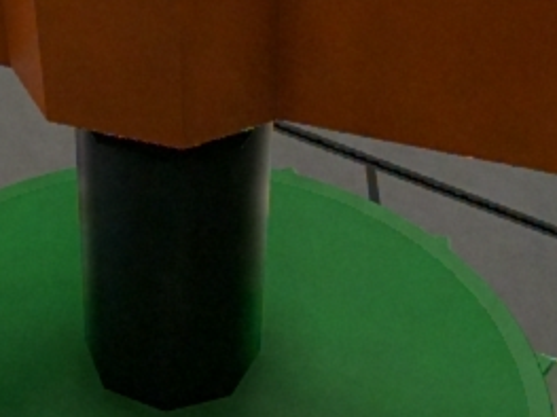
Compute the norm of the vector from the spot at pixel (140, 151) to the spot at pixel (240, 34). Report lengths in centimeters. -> 1.6 centimeters
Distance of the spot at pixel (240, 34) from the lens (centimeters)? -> 10.4 centimeters
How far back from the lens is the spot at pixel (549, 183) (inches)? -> 14.6 inches
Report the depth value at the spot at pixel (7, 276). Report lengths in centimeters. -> 15.0 centimeters
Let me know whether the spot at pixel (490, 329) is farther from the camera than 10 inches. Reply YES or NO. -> NO
